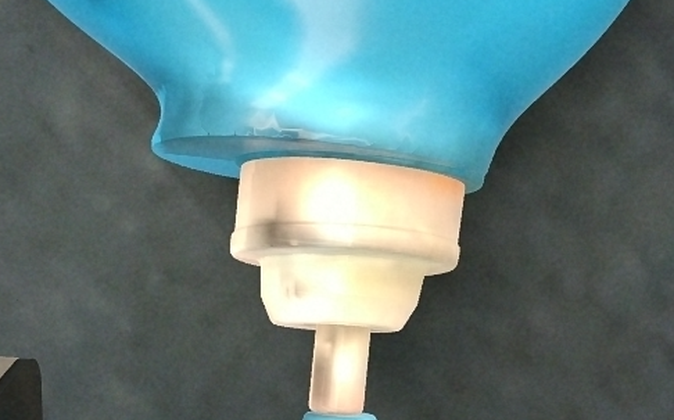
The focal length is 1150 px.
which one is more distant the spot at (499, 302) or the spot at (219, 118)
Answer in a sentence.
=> My answer is the spot at (499, 302).
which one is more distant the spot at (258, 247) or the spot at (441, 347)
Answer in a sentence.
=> My answer is the spot at (441, 347).
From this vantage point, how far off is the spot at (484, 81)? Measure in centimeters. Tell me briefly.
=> 17.1 cm from the camera.
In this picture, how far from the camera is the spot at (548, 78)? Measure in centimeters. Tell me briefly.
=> 18.2 cm from the camera.
